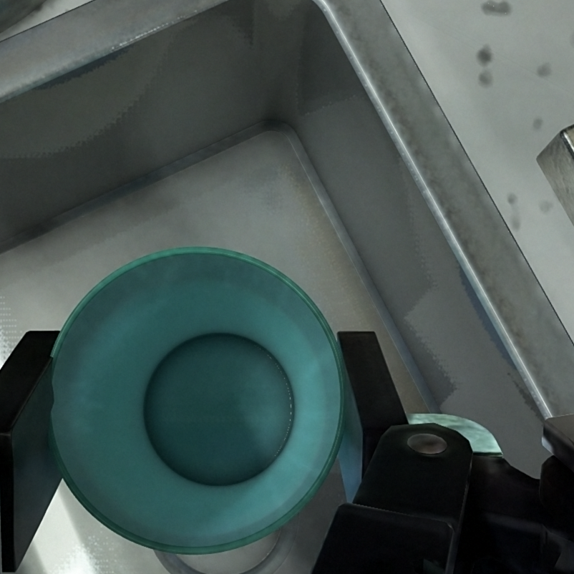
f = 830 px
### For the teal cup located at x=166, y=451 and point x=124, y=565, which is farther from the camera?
Point x=124, y=565.

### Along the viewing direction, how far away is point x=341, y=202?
10.0 in.

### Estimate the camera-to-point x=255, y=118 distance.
10.4 in.

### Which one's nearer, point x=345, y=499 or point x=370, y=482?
Point x=370, y=482.

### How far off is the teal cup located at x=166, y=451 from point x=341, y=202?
3.9 in.

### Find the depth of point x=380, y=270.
9.7 in.

